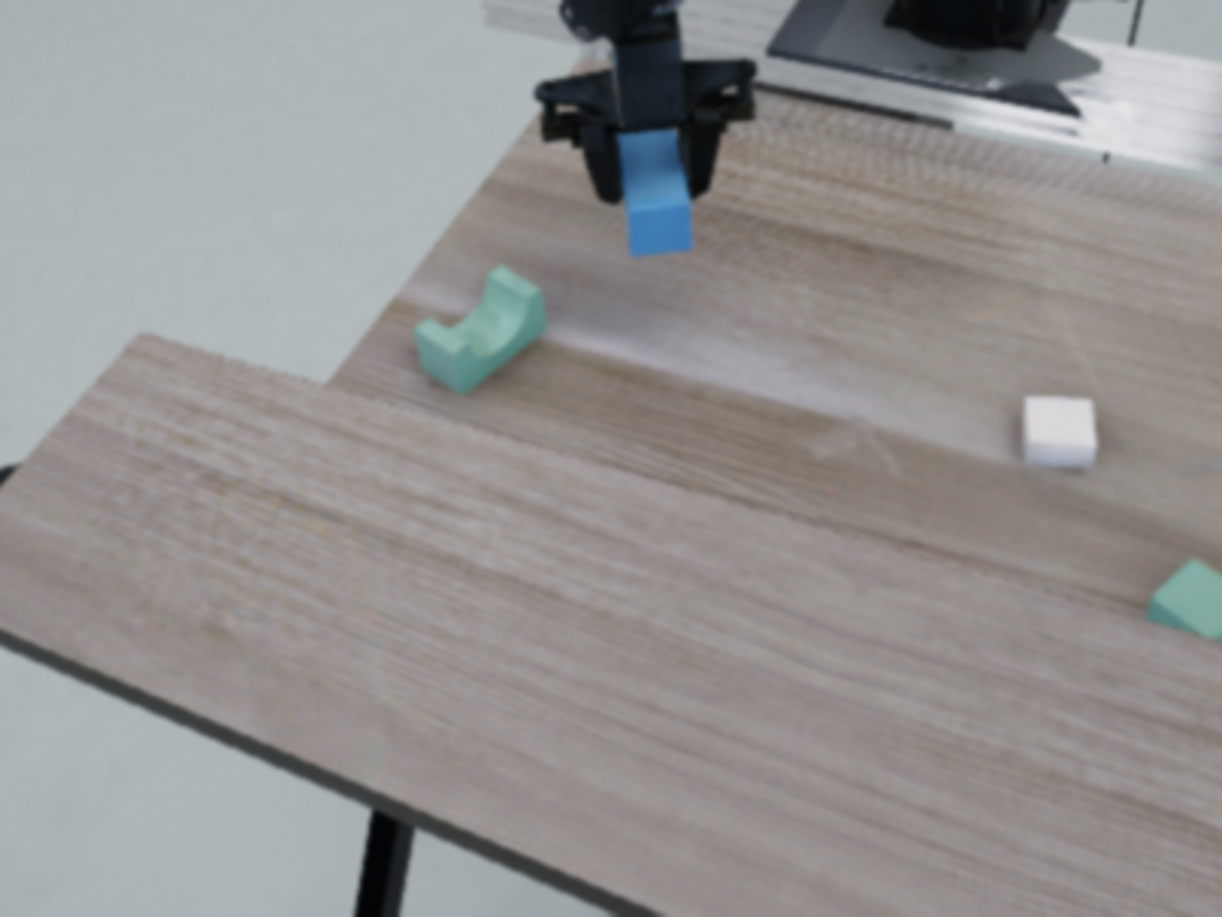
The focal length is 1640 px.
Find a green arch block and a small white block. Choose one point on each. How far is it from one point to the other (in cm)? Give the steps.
Green arch block: pixel (503, 319), depth ≈ 84.0 cm
Small white block: pixel (1072, 440), depth ≈ 74.1 cm
Difference across the image ≈ 26.2 cm
Depth difference = 84.0 − 74.1 = 9.9 cm
Distance = √(difference across the image² + depth difference²) = √(26.2² + 9.9²) = 28.0 cm
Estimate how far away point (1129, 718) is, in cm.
51.0
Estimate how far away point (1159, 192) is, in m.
0.875
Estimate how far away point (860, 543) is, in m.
0.570
